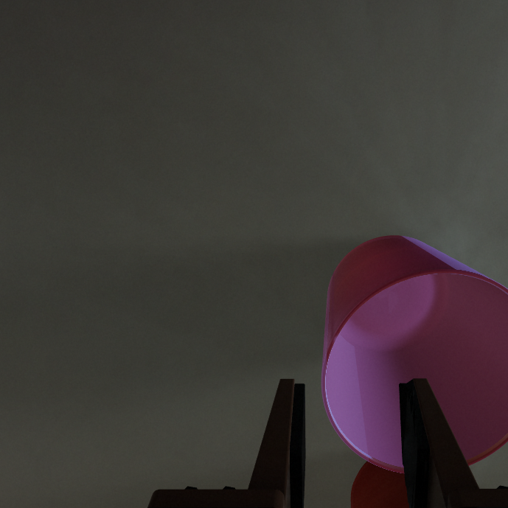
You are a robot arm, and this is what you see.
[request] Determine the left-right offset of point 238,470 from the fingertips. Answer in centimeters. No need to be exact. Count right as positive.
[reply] -5
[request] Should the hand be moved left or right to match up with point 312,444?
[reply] left
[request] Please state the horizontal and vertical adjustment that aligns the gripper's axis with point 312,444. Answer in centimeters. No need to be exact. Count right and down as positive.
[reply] [-1, 8]
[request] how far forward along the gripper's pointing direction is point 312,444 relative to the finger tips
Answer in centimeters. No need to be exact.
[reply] 11
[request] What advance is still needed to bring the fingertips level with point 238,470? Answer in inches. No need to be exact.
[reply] 4
